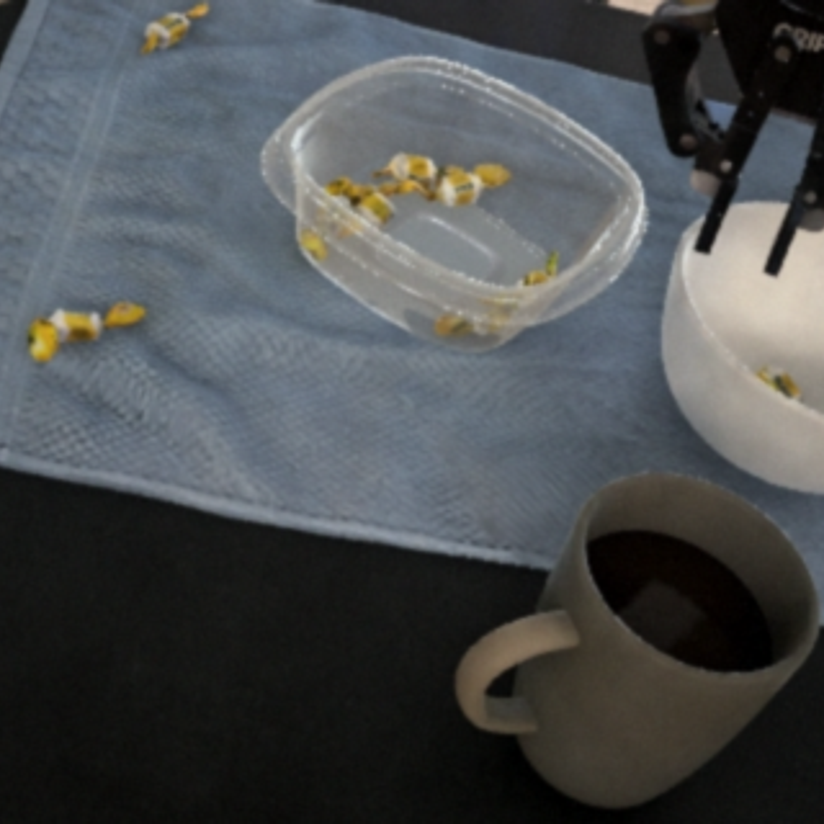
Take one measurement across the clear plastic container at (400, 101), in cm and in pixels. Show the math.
Physical size ≈ 17.1 cm
Edge pixels: (303, 103), (592, 295)
Size in pixels = √((592 - 303)² + (295 - 103)²) = 347 px
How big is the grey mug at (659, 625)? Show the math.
Physical size ≈ 12.7 cm
Edge pixels: (541, 775), (754, 506)
Size in pixels = √((754 - 541)² + (775 - 506)²) = 343 px
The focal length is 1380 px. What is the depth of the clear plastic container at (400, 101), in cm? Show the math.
Depth = focal length · physical size / size in pixels = 1380 · 17.1 / 347 = 68.0 cm
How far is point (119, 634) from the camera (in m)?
0.525
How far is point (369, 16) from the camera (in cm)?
86.5
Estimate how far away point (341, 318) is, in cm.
67.4
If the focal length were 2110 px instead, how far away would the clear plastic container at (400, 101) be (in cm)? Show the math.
Depth = focal length · physical size / size in pixels = 2110 · 17.1 / 347 = 104.0 cm
